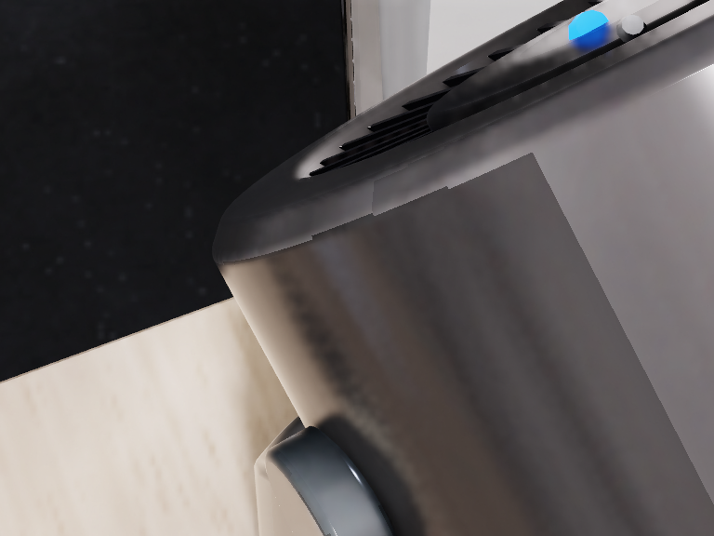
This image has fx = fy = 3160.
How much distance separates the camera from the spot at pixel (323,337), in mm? 439
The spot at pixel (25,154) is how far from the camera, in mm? 1438
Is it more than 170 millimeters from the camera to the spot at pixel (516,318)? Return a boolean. True
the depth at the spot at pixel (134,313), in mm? 1408
